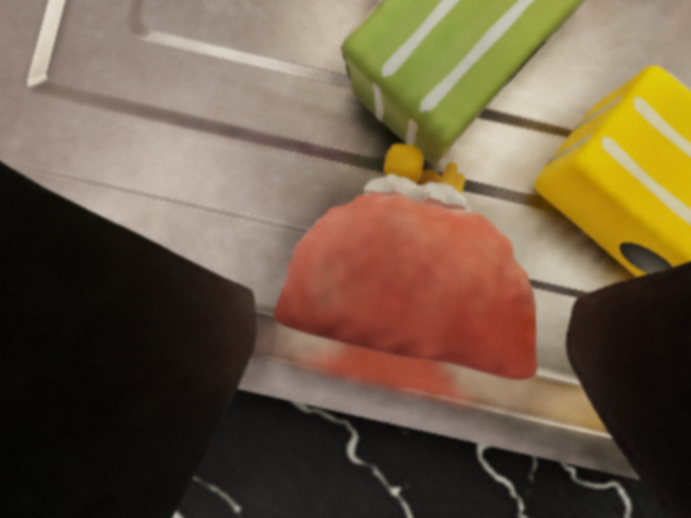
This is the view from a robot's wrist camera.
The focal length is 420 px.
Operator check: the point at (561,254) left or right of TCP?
Right.
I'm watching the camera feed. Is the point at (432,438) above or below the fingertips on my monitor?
Below.
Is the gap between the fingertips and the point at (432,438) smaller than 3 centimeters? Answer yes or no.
No.
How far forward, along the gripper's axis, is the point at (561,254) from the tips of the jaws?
Approx. 29 millimeters.
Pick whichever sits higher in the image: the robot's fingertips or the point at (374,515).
The robot's fingertips.
